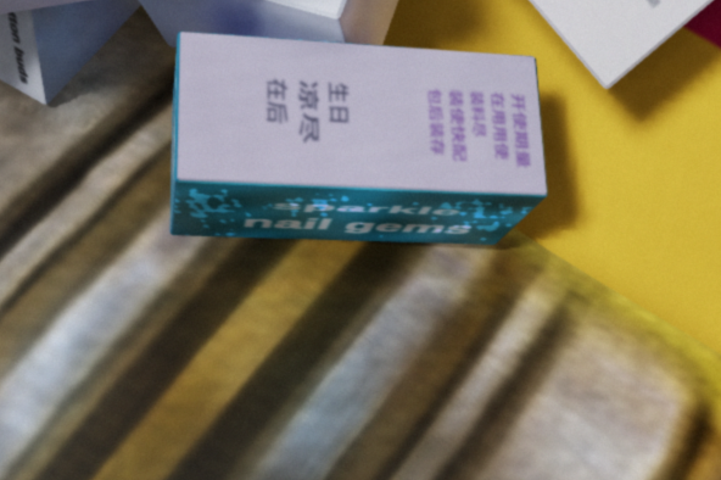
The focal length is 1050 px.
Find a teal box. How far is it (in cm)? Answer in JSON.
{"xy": [476, 141], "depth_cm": 19.0}
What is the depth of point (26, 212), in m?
0.200
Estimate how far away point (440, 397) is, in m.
0.200
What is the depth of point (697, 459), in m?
0.206
